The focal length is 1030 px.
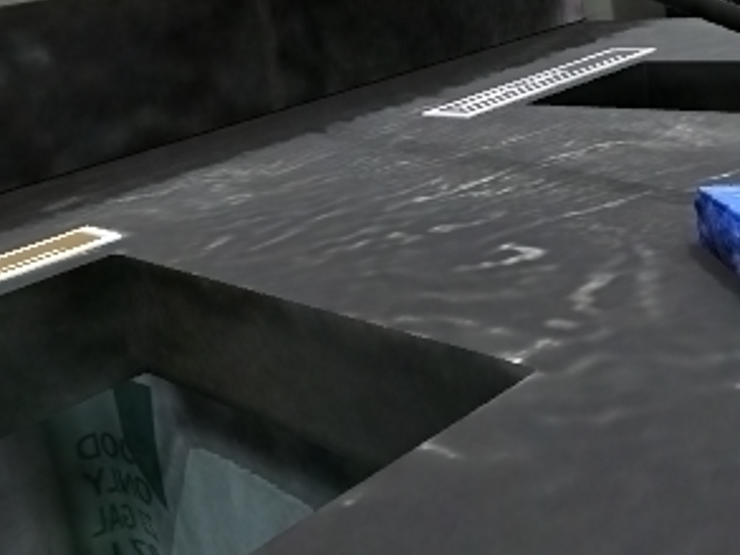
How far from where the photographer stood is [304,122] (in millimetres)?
653

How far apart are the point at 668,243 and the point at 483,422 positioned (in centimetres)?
12.5

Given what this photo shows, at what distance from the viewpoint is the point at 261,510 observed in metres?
0.47

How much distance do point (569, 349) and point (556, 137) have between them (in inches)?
9.79

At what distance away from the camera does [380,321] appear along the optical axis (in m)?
0.32

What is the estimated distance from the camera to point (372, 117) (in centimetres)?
63.2

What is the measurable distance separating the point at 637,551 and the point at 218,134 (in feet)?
1.68

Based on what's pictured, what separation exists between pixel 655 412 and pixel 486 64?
1.825 ft

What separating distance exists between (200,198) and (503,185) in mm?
156

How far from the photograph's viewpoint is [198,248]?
1.396 feet

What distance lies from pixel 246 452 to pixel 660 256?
225 mm

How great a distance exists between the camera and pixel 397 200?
44.3 centimetres

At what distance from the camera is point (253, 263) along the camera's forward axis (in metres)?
0.39

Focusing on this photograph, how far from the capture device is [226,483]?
486mm

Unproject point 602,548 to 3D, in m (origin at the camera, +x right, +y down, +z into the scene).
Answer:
(0.044, 0.051, 0.193)

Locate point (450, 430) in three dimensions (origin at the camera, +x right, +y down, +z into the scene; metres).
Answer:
(0.020, 0.036, 0.246)

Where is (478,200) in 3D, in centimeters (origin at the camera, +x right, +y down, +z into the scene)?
(4.5, -3.2, 42.3)

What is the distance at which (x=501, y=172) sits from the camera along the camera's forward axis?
458mm
